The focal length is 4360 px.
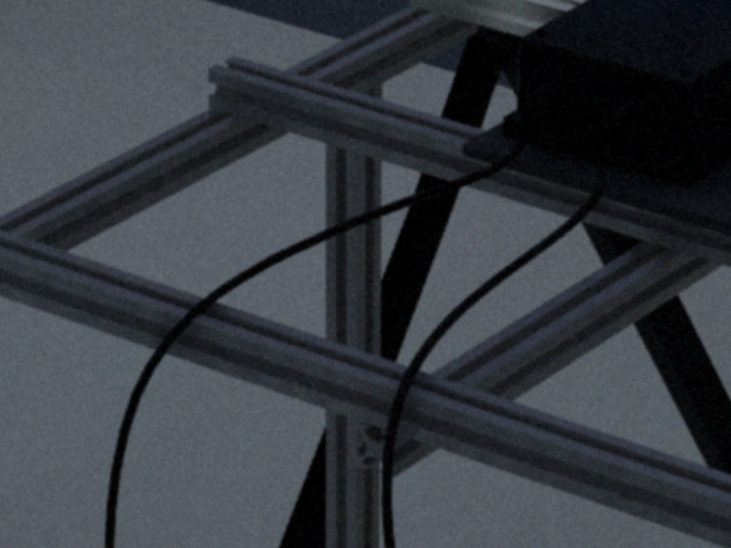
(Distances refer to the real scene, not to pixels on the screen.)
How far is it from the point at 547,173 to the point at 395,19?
0.799 feet

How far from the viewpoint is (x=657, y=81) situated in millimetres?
1881

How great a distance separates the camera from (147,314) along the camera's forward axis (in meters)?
1.795

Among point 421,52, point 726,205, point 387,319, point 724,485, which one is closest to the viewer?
point 724,485

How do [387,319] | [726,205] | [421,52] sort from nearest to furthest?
[726,205] < [421,52] < [387,319]

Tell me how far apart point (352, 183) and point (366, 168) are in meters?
0.014

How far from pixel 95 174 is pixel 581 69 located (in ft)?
0.746

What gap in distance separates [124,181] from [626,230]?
0.750 ft

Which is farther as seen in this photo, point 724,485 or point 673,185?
point 673,185

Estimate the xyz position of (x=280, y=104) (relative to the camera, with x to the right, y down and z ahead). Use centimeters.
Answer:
(-3.9, -7.8, 200.6)

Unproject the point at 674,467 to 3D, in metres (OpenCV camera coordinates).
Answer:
(0.118, 0.074, 1.670)

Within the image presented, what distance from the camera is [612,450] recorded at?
1.688 m

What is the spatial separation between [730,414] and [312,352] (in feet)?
3.949

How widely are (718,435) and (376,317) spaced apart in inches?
31.69

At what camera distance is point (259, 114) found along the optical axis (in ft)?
6.586

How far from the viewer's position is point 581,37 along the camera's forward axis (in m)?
1.915

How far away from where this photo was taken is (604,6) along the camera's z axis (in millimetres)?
1948

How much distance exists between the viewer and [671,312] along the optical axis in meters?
2.823

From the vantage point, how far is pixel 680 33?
1.920m

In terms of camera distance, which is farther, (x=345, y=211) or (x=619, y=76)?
(x=345, y=211)

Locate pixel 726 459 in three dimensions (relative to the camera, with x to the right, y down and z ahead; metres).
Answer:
(0.243, 0.125, 2.940)

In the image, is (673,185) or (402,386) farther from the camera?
(673,185)

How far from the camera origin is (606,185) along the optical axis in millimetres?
1887
